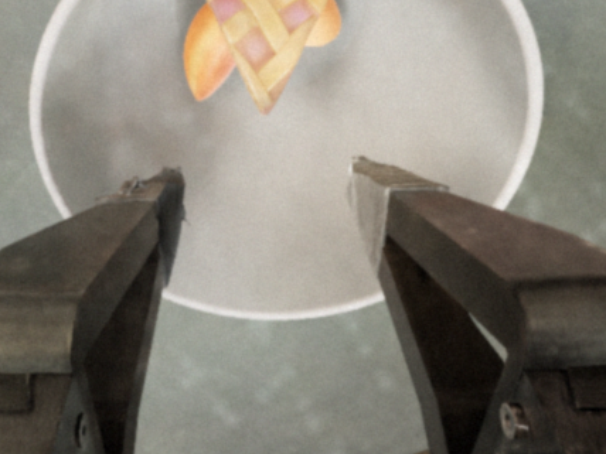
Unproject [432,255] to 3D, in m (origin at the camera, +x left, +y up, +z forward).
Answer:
(-0.022, -0.005, 0.108)

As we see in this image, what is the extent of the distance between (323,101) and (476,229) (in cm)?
15.4

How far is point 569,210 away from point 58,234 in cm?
27.7

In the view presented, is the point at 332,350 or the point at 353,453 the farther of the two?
the point at 353,453

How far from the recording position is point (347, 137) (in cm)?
23.5

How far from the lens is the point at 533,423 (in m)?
0.081

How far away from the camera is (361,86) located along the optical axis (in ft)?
0.782

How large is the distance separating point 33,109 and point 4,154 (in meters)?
0.154

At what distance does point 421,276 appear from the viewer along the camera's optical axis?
5.17 inches

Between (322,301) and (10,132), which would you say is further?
(10,132)

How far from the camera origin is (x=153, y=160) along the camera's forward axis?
0.209 meters

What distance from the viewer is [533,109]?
0.488 ft

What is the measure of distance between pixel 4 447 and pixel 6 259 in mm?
31

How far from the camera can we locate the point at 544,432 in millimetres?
79

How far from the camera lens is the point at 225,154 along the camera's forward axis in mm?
235

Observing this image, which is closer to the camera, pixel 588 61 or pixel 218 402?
pixel 588 61

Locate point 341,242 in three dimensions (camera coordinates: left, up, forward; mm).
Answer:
(-12, -5, 204)
